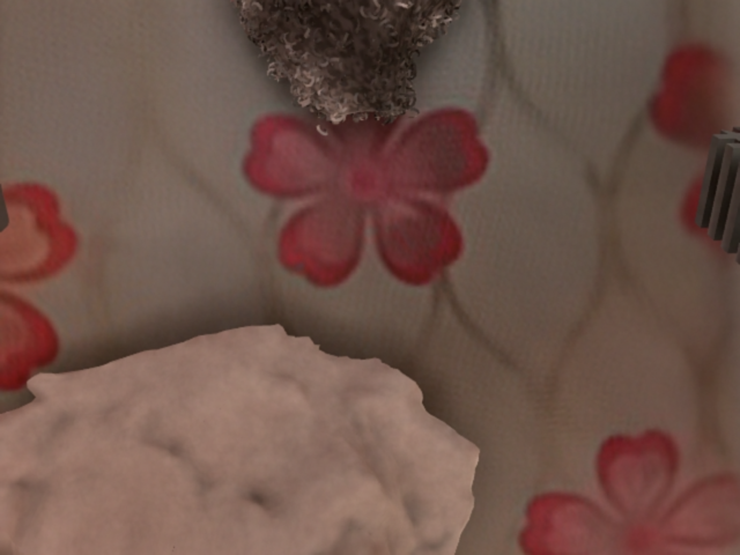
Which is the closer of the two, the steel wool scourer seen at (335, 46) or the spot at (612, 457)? The steel wool scourer seen at (335, 46).
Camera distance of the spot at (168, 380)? ~22.4 centimeters.
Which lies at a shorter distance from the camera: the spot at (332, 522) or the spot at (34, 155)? The spot at (332, 522).
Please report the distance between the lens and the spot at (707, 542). ~28.3 centimeters.
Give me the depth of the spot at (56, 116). ~23.9 centimeters.
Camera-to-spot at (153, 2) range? ~23.2 centimeters.
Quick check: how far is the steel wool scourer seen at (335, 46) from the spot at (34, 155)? ~11.3 centimeters.
